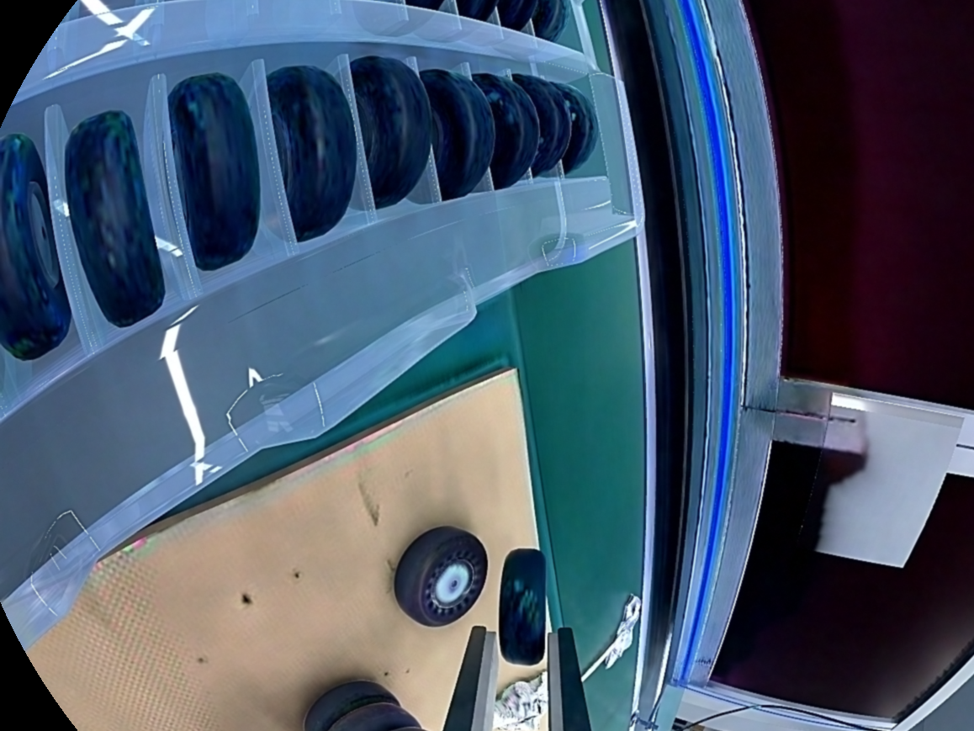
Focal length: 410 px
Query: how far to the black wheel at (440, 555) from the fingertips
Result: 4.6 cm in a straight line.
